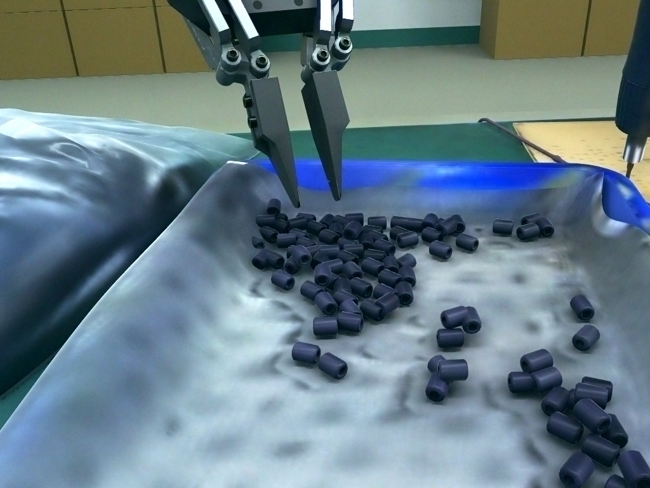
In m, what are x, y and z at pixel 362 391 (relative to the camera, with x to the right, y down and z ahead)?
(0.015, 0.059, 0.253)

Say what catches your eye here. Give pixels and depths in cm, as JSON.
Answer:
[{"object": "dark sleeve", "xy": [331, 368], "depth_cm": 25.6}]

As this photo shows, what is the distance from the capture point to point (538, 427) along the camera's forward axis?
9.13 inches

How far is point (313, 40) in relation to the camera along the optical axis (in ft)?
0.99

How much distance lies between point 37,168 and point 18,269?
7.3 centimetres

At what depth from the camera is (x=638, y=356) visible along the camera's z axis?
25.8 cm

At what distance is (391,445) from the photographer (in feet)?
0.75

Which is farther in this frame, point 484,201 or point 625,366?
point 484,201

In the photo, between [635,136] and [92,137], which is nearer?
[635,136]

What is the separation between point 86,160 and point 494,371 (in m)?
0.26

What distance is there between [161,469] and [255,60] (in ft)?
0.58

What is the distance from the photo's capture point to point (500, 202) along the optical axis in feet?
1.24

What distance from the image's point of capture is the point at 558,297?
0.31 m

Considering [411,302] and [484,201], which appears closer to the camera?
[411,302]

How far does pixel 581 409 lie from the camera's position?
22.0 centimetres

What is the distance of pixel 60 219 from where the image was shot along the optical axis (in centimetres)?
31.2

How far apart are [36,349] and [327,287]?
13.6 cm

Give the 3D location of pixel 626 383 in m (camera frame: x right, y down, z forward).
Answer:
(0.119, 0.055, 0.251)
